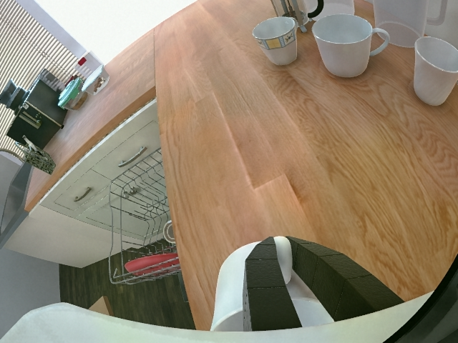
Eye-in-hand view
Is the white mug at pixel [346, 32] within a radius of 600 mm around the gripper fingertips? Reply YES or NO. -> YES
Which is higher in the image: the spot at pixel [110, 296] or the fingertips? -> the fingertips
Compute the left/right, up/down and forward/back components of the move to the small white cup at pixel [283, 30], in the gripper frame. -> right 79 mm, then up 316 mm, then forward 261 mm
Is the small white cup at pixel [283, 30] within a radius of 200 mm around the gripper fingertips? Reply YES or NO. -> NO
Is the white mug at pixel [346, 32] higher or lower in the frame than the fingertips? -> higher
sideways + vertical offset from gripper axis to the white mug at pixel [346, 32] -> right 183 mm, then up 291 mm
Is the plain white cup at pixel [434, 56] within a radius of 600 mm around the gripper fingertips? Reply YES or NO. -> YES
